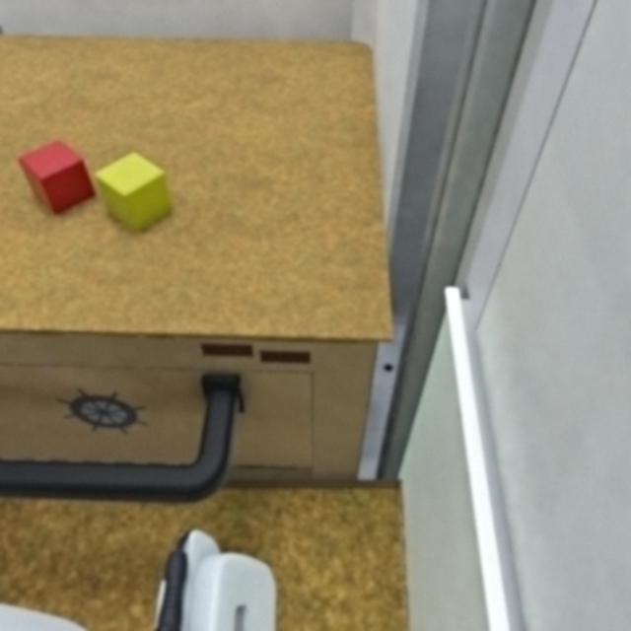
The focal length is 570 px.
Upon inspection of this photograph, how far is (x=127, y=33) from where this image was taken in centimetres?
61.5

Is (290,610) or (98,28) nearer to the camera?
(290,610)

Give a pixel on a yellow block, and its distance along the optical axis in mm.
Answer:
[132, 201], 400 mm

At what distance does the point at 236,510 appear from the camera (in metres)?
0.491

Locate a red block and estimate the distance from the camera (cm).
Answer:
(58,167), 41.1 cm

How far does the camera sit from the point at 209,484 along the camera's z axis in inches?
14.19

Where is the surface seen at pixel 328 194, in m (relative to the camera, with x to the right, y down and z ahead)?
(0.011, -0.096, 0.449)

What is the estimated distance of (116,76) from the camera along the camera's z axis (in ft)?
1.851

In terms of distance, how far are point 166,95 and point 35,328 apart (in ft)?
0.937

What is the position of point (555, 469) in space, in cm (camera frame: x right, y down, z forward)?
(8.7, 5.6, 20.5)

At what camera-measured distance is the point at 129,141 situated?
49.4cm

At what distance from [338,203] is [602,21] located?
271 mm

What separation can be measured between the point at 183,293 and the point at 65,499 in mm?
154

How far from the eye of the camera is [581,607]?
18.1cm

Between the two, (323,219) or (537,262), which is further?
(323,219)

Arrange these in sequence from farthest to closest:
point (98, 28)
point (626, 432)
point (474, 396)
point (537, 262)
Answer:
point (98, 28) > point (474, 396) > point (537, 262) > point (626, 432)

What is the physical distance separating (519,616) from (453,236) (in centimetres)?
21.0

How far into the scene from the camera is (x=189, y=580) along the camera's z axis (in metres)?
0.279

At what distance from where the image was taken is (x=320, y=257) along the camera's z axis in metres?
0.405
